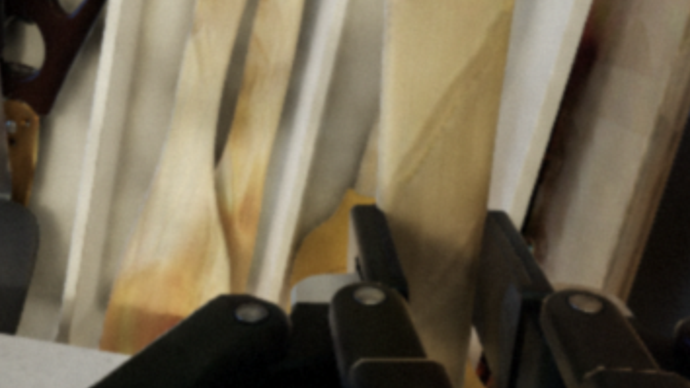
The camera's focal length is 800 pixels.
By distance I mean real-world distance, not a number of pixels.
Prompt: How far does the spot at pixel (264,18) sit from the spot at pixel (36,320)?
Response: 18.5 centimetres.

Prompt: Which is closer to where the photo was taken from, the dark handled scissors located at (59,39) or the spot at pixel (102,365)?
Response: The spot at pixel (102,365).

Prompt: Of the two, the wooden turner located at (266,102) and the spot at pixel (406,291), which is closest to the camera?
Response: The spot at pixel (406,291).

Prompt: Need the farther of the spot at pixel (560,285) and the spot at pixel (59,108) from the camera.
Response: The spot at pixel (59,108).

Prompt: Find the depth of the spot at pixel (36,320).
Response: 38.6 centimetres.

